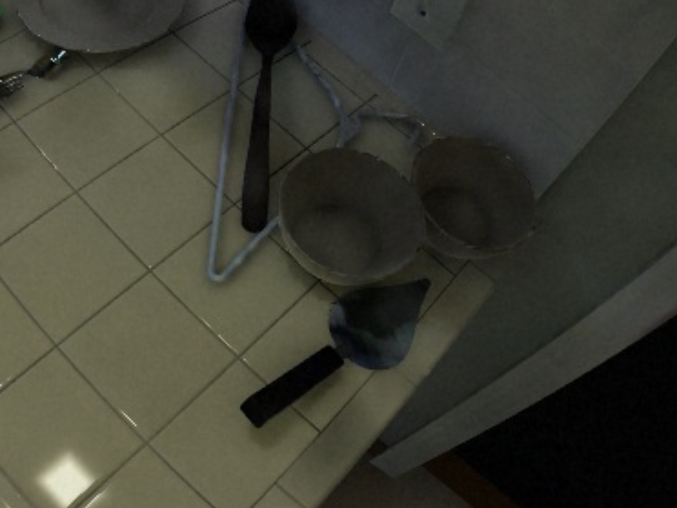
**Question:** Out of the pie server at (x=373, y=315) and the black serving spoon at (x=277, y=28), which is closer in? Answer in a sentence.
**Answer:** Pretty sure it's the pie server.

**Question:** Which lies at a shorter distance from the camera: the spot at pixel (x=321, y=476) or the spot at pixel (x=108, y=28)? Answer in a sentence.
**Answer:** The spot at pixel (x=321, y=476) is in front.

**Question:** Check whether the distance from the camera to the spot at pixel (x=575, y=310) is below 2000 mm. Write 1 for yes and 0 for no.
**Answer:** 1

